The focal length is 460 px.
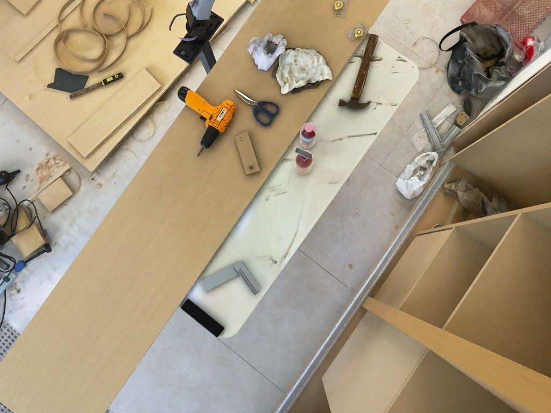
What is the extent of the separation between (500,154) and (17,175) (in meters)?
2.346

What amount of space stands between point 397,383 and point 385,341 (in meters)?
0.353

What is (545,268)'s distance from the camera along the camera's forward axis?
1192 mm

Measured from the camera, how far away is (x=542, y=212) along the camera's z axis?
112.6 centimetres

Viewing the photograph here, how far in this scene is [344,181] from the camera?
162.1 centimetres

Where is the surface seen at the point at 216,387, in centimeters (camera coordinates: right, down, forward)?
(-29.1, 89.4, 227.1)

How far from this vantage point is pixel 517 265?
1195 mm

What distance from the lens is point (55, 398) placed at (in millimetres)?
1546

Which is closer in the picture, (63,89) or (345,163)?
(345,163)

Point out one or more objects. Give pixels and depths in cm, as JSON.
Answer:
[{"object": "narrow board", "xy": [147, 84], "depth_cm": 239.1}, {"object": "grey tool bag", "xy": [468, 72], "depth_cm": 228.9}, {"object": "dark sheet", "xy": [64, 78], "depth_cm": 242.2}, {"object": "white rag", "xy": [305, 61], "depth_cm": 163.8}]

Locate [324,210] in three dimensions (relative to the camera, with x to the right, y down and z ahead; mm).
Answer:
(171, 14, 1611)

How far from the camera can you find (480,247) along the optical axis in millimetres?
1683

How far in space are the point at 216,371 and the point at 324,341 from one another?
1.858ft

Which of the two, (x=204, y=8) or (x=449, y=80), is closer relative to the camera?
(x=204, y=8)

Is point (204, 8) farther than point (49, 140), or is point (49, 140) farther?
point (49, 140)

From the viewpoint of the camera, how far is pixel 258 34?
1.676 metres

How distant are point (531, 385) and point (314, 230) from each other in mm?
1674

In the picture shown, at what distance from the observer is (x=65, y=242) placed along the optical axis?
237.8cm
